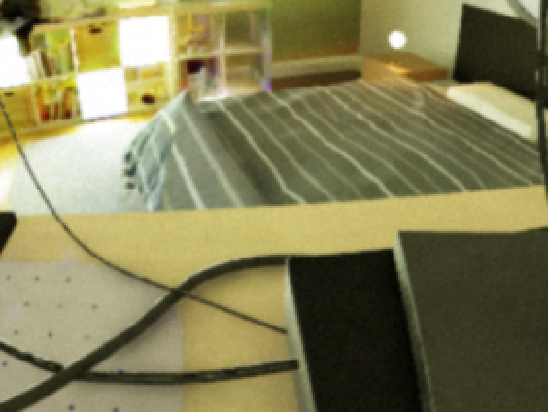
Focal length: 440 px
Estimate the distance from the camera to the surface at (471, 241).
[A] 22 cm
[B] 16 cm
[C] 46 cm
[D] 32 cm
D
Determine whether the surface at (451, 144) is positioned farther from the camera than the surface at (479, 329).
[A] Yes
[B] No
A
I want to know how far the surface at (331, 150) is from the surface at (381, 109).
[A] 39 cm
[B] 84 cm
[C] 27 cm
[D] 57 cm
D
